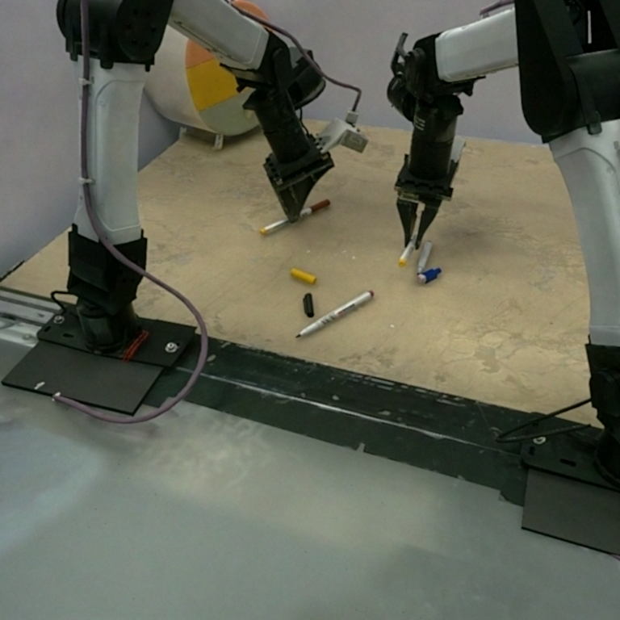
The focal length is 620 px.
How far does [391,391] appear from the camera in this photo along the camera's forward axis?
72.1 centimetres

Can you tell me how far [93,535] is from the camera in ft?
1.936

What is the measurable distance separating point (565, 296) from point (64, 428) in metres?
0.661

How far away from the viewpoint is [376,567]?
555 mm

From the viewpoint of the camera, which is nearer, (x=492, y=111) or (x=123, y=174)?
(x=123, y=174)

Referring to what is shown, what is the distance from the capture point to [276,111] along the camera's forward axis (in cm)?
88.0

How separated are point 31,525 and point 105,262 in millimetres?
281

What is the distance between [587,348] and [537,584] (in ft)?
0.715

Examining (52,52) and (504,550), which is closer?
(504,550)

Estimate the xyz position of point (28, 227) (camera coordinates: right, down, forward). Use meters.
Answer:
(-0.461, -0.136, 1.019)

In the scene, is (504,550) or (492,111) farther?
(492,111)

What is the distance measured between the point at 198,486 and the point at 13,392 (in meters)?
0.277

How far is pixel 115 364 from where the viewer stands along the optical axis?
76.0 centimetres

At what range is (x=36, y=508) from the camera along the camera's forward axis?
61.5 centimetres

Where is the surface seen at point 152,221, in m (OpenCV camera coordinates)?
(-0.265, -0.149, 1.045)

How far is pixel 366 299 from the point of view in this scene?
85.4cm

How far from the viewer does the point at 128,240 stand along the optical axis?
28.27 inches

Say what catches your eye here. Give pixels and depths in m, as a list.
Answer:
- white pen [343,311]: 0.832 m
